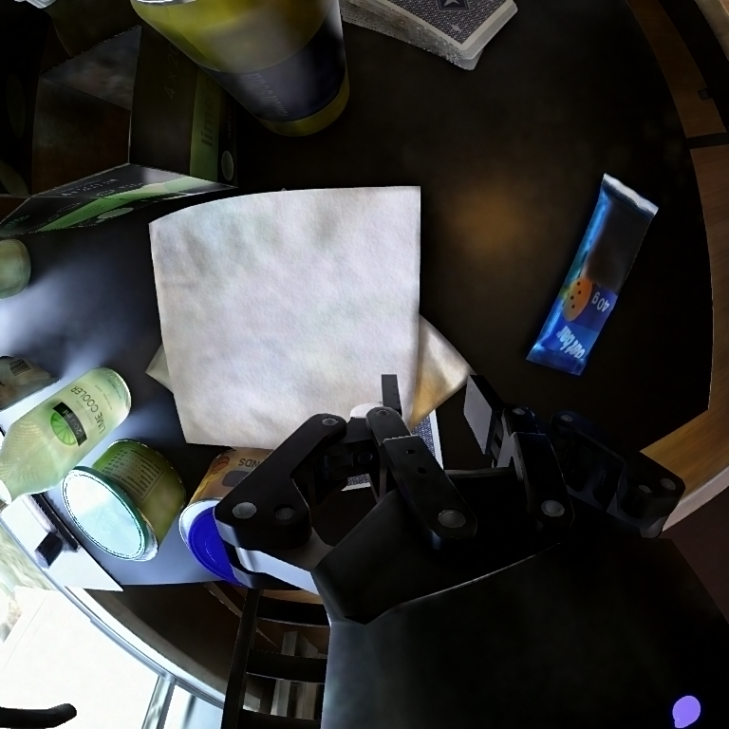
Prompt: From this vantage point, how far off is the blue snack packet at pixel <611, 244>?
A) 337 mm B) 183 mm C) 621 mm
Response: B) 183 mm

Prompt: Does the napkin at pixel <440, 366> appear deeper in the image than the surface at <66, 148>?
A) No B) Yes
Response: B) Yes

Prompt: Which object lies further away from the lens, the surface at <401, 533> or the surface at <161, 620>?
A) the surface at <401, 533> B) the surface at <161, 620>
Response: B) the surface at <161, 620>

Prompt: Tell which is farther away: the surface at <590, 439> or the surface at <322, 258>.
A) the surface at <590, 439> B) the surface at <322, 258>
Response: B) the surface at <322, 258>

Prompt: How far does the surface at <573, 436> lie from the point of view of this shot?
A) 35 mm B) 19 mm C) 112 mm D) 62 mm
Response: C) 112 mm

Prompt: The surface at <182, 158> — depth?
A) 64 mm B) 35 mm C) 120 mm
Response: C) 120 mm

